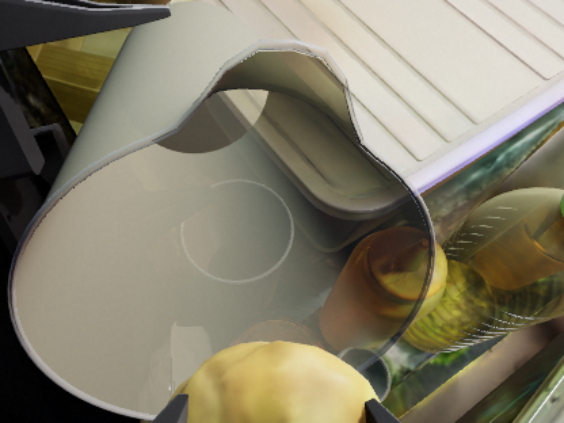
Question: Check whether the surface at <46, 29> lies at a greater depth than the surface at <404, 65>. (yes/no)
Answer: No.

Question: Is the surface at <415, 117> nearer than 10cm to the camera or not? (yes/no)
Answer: No.

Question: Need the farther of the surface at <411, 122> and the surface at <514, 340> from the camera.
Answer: surface at <514, 340>

